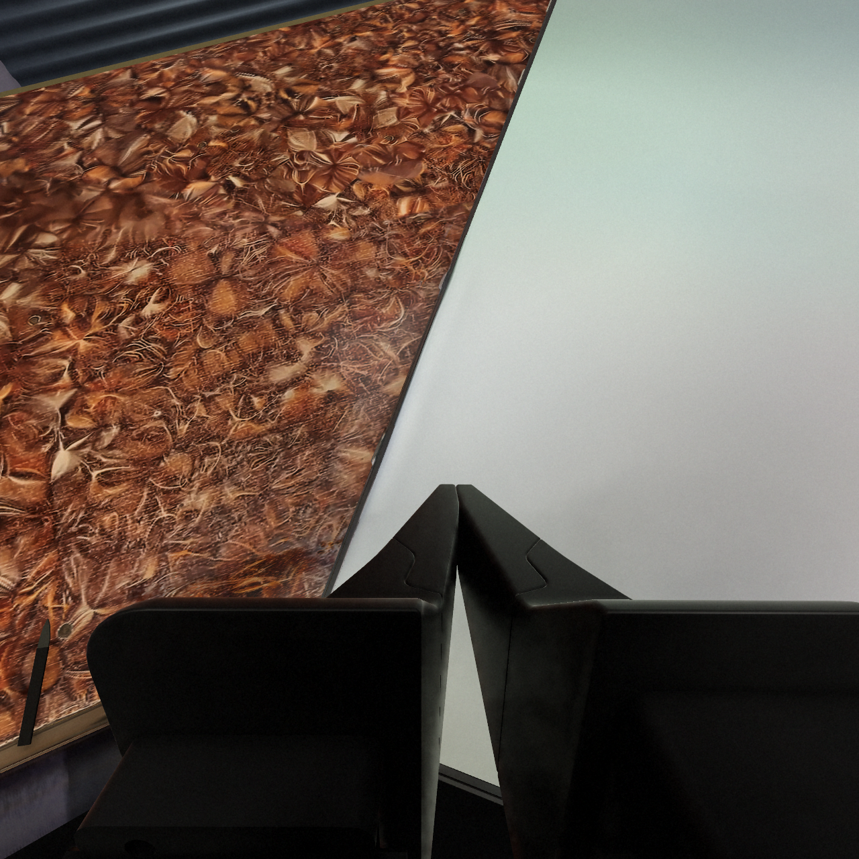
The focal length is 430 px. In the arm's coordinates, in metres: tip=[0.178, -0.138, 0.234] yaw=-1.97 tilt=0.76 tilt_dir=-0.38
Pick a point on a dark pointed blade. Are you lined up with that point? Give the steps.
Dark pointed blade: at (23, 733)
Spot straight below the gripper: (444, 566)
Gap right in the image ~ -0.289 m
Gap up in the image ~ -0.105 m
Image right, in the arm's axes = (cos(yaw), sin(yaw)) = (cos(-1.97), sin(-1.97)) = (-0.389, -0.921)
Image up, in the arm's axes = (-sin(yaw), cos(yaw)) = (0.921, -0.389)
Move = gap right * image right + gap up * image up = -0.289 * (-0.389, -0.921) + (-0.105) * (0.921, -0.389) = (0.016, 0.307) m
Goal = tip + move = (0.178, -0.138) + (0.016, 0.307) = (0.194, 0.169) m
Distance to move = sqrt(0.016**2 + 0.307**2) = 0.307 m
Lined up (within 0.02 m)? 0.307 >= 0.02, so no
